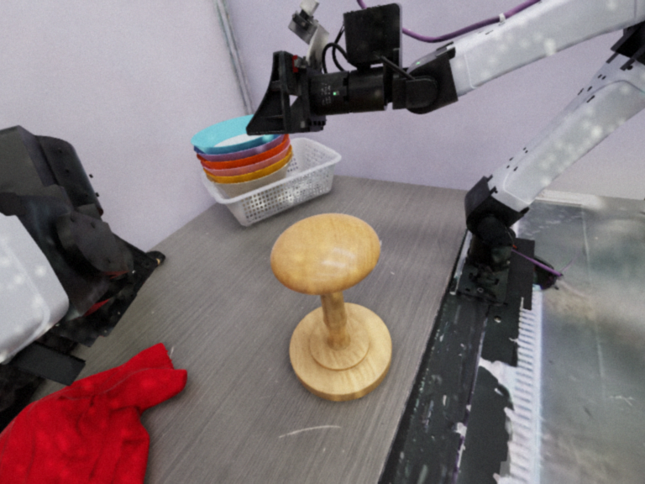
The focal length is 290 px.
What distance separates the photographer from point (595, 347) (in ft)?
1.328

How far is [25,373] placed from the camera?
17.62 inches

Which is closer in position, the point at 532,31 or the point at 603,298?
the point at 532,31

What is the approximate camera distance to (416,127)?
777 mm

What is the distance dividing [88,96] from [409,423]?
2.767 ft

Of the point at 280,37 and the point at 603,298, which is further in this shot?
the point at 280,37

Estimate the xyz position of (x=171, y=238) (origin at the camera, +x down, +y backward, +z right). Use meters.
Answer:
(-0.011, -0.789, -0.409)

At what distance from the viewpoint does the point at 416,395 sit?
0.390 metres

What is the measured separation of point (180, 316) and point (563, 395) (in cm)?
60.2

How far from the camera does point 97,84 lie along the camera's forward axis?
0.622 m

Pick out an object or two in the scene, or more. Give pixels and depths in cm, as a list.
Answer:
- wooden hat stand [310,254]: 29.7 cm
- purple hat [267,146]: 67.7 cm
- white plastic bin [215,191]: 72.8 cm

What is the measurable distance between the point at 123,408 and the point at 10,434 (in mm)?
131

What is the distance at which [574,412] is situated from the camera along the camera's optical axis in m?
0.350

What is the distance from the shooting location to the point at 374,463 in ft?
1.120

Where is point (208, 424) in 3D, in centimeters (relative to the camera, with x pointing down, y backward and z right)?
(24.9, -40.0, -15.6)

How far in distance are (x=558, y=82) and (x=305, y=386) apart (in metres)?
0.743

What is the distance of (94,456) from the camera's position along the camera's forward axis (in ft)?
1.152

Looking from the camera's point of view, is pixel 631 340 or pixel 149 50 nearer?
pixel 631 340
